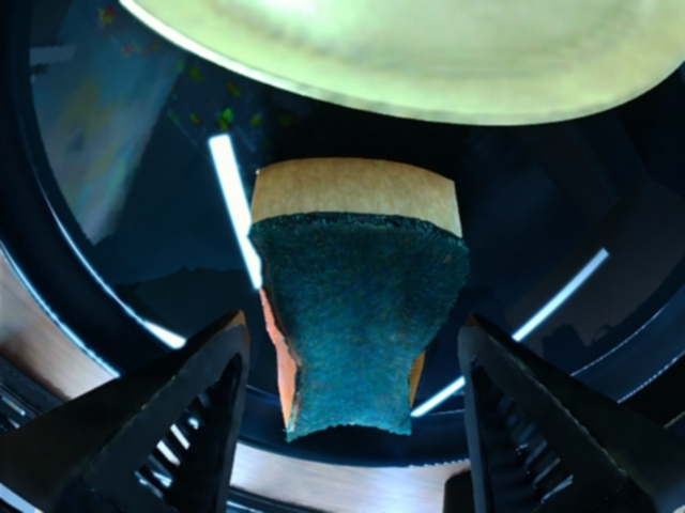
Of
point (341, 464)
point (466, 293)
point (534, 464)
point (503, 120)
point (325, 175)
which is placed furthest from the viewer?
point (534, 464)

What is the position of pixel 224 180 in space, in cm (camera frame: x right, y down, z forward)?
(-3.5, -2.3, 9.5)

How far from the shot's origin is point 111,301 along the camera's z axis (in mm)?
122

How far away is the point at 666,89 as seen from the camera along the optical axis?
0.07 m

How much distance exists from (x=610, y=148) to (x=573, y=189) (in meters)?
0.02

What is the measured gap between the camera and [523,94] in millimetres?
67

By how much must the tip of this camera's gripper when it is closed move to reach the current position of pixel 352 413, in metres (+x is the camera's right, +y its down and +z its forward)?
(0.000, 0.035, 0.014)

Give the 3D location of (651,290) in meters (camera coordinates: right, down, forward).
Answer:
(0.147, 0.016, 0.114)

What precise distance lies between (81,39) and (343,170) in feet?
0.31

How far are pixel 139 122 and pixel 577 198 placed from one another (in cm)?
14.1

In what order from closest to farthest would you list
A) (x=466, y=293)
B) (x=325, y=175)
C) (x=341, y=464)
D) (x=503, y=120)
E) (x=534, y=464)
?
1. (x=503, y=120)
2. (x=325, y=175)
3. (x=466, y=293)
4. (x=341, y=464)
5. (x=534, y=464)

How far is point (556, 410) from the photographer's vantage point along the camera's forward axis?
0.05 meters

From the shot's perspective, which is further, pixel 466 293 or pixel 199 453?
pixel 466 293

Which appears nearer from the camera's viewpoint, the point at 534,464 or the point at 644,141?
the point at 644,141

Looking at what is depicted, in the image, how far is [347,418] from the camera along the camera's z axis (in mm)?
116

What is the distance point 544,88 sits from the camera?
6.6 centimetres

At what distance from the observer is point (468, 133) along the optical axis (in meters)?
0.09

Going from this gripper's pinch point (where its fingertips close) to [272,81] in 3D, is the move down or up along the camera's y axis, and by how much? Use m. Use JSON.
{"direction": "up", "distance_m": 0.056}

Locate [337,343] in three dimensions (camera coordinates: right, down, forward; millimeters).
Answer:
(-1, 23, 89)

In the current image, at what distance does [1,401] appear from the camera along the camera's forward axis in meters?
0.15

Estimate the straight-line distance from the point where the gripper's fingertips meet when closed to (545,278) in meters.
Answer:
0.07

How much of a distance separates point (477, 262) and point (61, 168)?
152 mm

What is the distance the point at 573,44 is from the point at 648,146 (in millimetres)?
50

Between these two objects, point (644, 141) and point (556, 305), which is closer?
point (644, 141)

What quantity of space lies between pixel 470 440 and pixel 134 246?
128 mm

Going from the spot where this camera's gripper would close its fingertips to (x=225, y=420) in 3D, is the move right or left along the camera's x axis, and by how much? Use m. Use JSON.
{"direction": "left", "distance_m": 0.035}

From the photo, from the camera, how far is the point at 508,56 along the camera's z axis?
70mm
